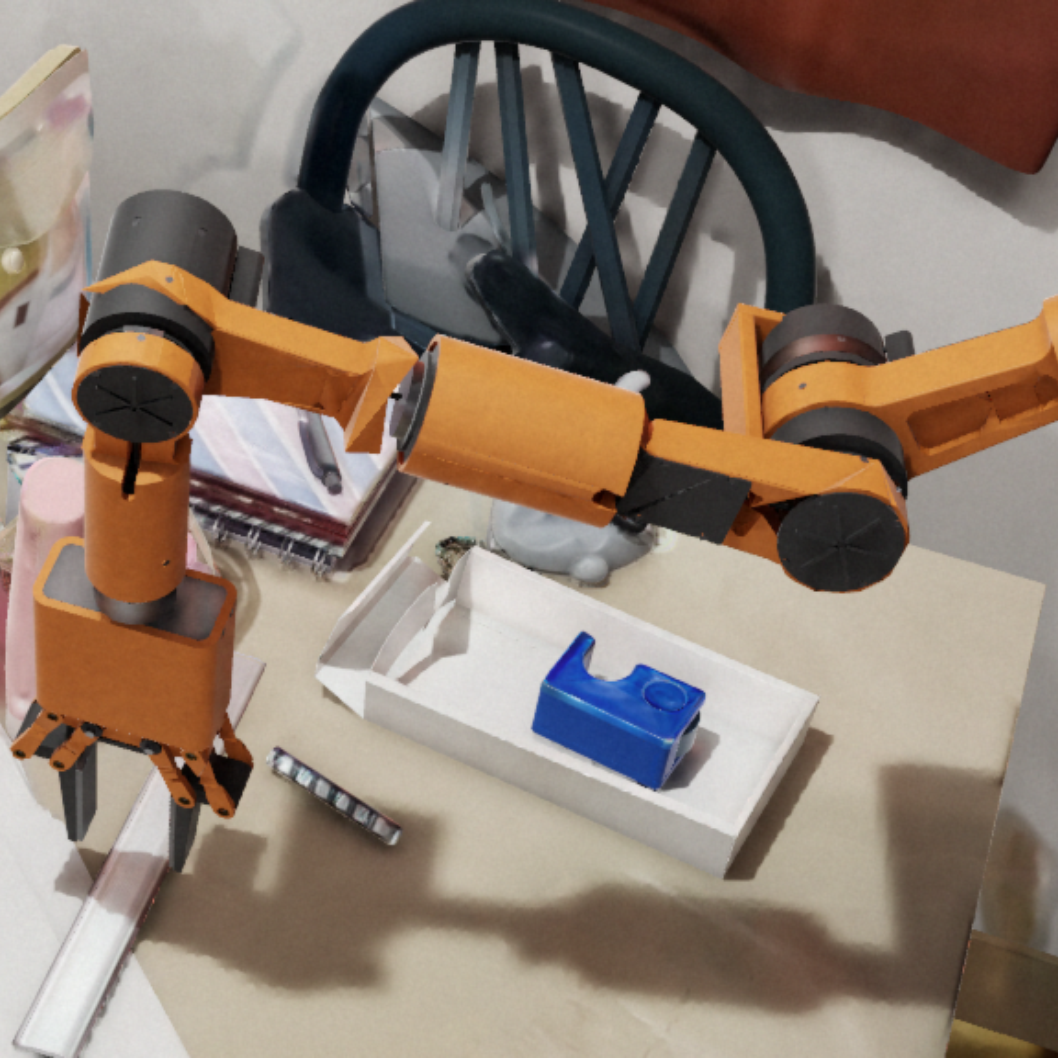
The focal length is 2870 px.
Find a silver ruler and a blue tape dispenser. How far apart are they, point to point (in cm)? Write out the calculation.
Silver ruler: at (122, 904), depth ≈ 141.2 cm
Blue tape dispenser: at (636, 713), depth ≈ 154.0 cm
Offset in the image plane ≈ 26.8 cm
Depth offset = 154.0 − 141.2 = 12.8 cm
Distance = √(offset in the image plane² + depth offset²) = √(26.8² + 12.8²) = 29.7 cm
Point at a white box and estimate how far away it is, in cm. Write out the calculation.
Position in the image: (463, 640)
Edges: (354, 601), (775, 789)
Apparent size = √((775 − 354)² + (789 − 601)²) = 461 px
Physical size ≈ 26.2 cm
Distance from the camera = focal length × physical size / apparent size = 2870 × 26.2 / 461 = 163.1 cm
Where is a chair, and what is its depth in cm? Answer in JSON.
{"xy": [660, 78], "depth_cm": 192.5}
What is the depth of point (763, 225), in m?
1.958
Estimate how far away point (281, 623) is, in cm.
160.3
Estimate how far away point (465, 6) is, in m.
1.943
